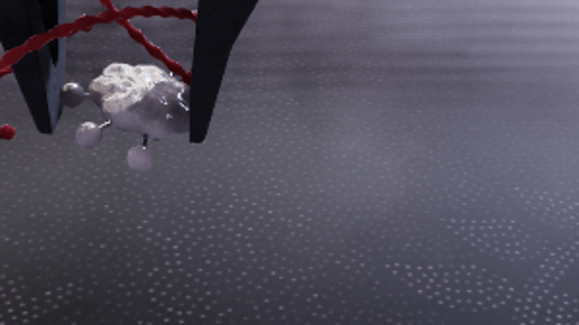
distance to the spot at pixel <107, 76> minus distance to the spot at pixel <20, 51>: 4.4 cm
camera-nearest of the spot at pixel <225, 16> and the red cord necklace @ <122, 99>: the spot at pixel <225, 16>
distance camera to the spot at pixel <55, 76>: 23.3 cm
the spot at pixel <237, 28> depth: 20.7 cm
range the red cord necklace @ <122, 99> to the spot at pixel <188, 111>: 1.6 cm
